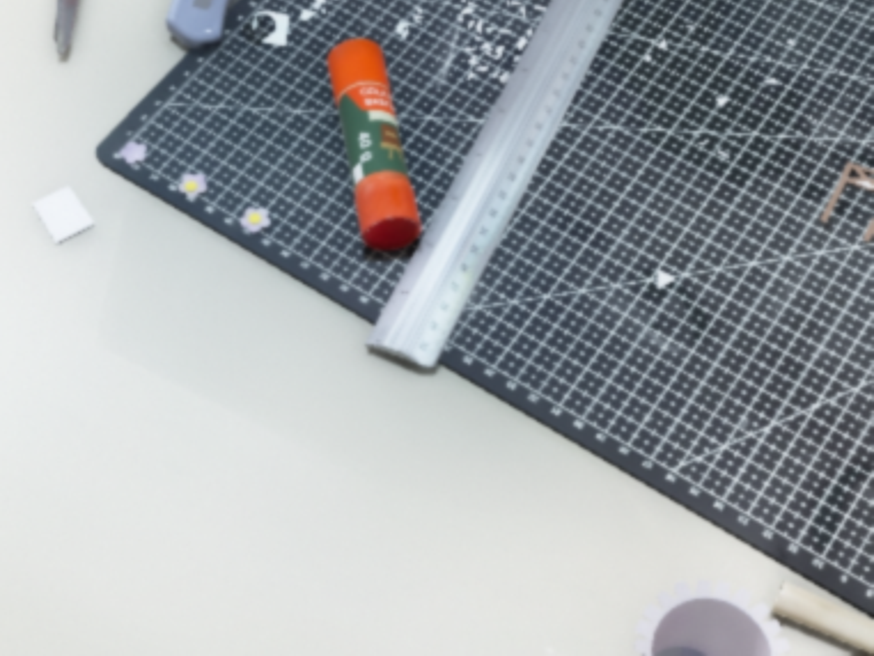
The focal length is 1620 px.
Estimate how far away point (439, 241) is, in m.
0.668
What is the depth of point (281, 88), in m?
0.723
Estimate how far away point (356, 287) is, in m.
0.664
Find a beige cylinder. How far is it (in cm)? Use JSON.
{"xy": [856, 631], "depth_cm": 56.7}
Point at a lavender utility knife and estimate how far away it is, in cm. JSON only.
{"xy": [184, 17], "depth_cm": 73.5}
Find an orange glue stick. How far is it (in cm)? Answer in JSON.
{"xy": [391, 223], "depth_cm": 65.8}
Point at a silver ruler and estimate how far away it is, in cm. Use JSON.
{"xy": [437, 285], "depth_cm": 65.5}
